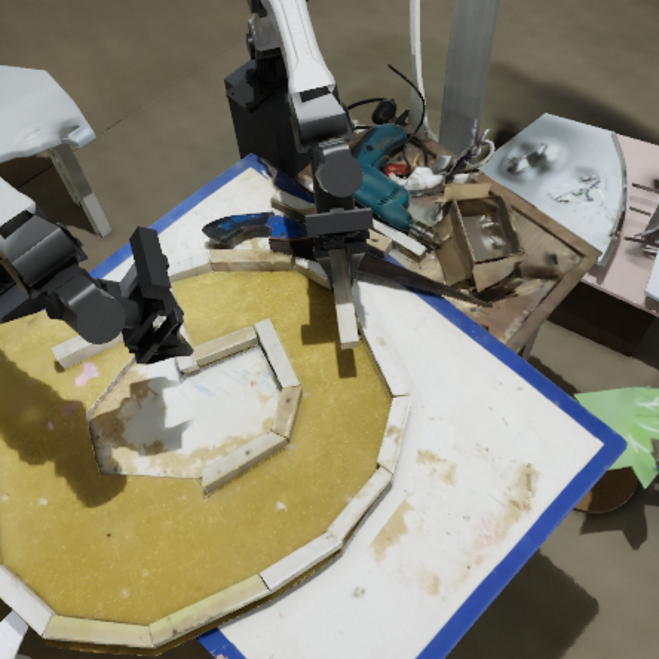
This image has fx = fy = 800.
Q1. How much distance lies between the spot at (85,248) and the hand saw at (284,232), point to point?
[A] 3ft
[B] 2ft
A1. A

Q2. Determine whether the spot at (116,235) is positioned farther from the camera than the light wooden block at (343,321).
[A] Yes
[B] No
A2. A

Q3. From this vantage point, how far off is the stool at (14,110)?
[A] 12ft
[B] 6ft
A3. B

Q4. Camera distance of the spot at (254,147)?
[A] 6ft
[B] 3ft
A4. A

